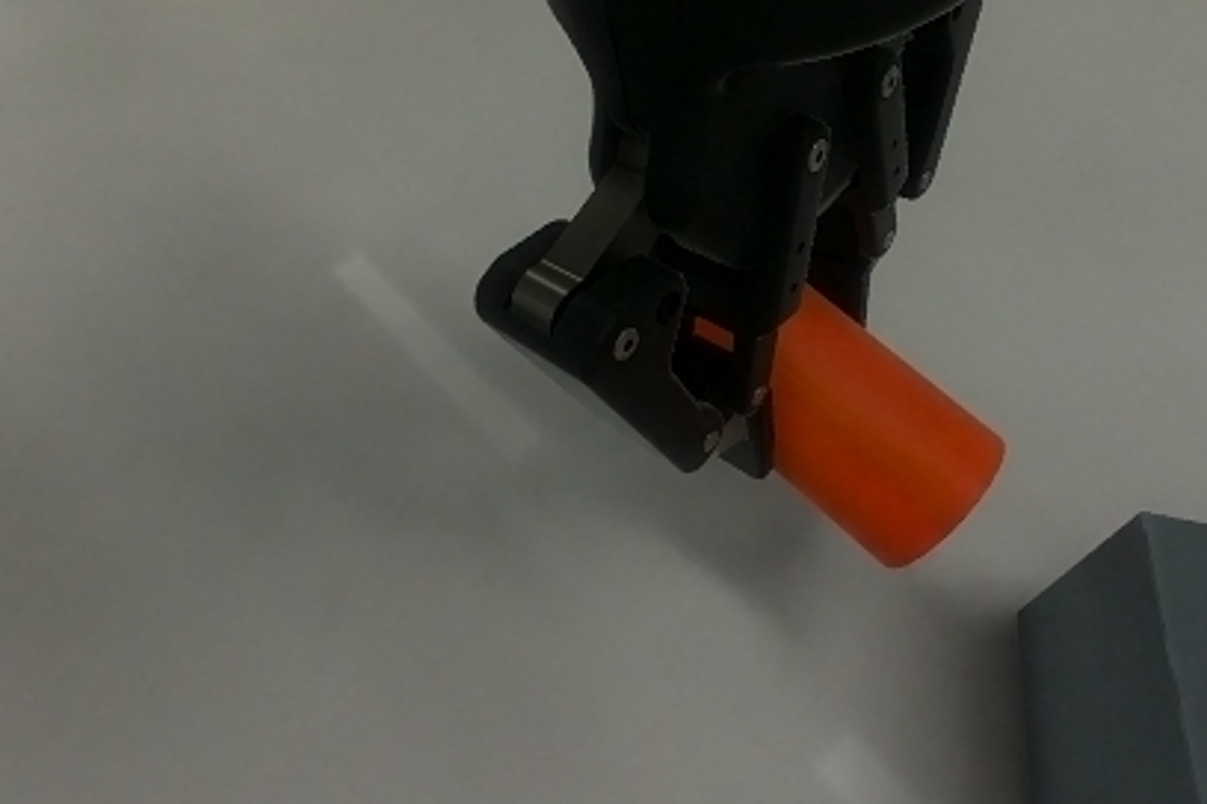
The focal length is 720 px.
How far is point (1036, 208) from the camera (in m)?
0.342
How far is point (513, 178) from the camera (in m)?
0.377
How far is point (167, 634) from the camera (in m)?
0.242
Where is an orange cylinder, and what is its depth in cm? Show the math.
Location: (847, 418)
Opposite edges: (808, 499), (913, 366)
Size in the image = √((913 − 808)² + (499 − 366)²) = 169 px
True size ≈ 4.4 cm
Distance from the camera = focal length × true size / size in the image = 720 × 4.4 / 169 = 18.7 cm
